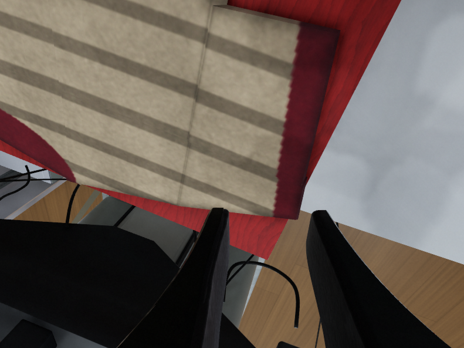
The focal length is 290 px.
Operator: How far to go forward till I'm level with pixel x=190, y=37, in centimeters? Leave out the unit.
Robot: 5.2
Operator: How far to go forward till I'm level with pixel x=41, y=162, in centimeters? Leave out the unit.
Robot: 7.6
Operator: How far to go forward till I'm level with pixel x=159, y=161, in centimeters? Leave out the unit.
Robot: 5.5
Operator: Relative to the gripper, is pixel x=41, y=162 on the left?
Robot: Yes
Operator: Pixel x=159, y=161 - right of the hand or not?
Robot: No
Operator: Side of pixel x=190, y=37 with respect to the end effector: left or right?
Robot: left
